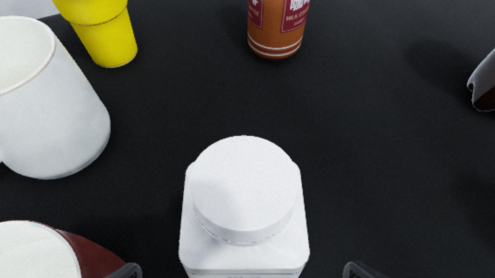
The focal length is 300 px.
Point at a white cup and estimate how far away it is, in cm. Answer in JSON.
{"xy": [4, 85], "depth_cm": 25.2}
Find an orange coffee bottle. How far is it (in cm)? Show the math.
Location: (273, 7)
Opposite edges: (247, 13), (307, 13)
Apparent size = 307 - 247 = 60 px
Physical size ≈ 5.6 cm
Depth = focal length × physical size / apparent size = 300 × 5.6 / 60 = 28.0 cm
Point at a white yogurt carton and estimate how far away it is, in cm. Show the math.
Location: (247, 252)
Opposite edges: (181, 219), (305, 219)
Apparent size = 305 - 181 = 124 px
Physical size ≈ 5.2 cm
Depth = focal length × physical size / apparent size = 300 × 5.2 / 124 = 12.6 cm
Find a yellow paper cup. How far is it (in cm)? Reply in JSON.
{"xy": [87, 19], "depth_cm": 26.5}
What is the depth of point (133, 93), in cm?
30.2
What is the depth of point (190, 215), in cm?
12.5
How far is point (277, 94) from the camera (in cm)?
29.8
